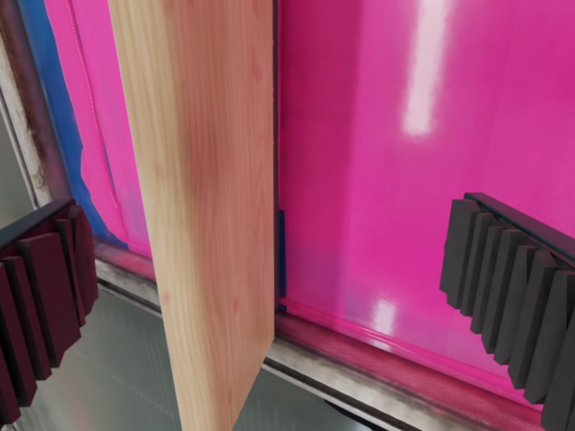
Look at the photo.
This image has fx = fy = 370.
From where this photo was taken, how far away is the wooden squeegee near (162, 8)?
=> 9.8 centimeters
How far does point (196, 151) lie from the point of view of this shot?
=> 12.4 centimeters
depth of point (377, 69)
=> 18.4 centimeters
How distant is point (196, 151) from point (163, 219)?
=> 2.7 centimeters
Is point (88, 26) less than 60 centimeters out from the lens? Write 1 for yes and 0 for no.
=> 1
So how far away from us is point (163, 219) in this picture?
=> 12.9 centimeters
